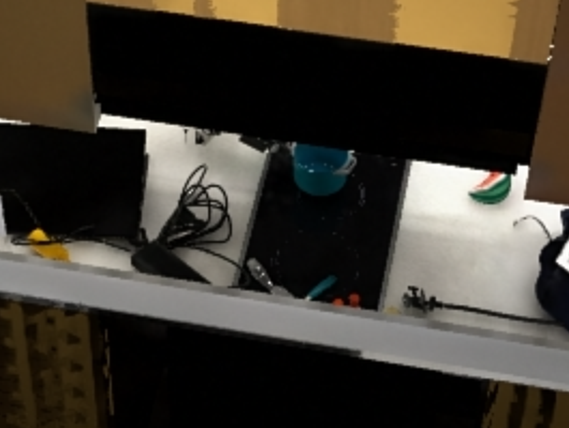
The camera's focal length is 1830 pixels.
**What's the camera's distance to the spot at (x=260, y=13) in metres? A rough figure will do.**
Approximately 3.0 m.

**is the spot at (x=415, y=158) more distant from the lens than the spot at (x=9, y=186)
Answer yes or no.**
No.

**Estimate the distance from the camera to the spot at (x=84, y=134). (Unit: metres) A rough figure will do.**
I'd say 3.8 m.

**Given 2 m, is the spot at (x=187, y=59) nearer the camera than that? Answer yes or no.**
No.

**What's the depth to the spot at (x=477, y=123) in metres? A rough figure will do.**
It's roughly 3.0 m from the lens.

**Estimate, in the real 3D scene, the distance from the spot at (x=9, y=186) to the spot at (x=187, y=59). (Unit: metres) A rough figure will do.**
It comes to 0.8 m.

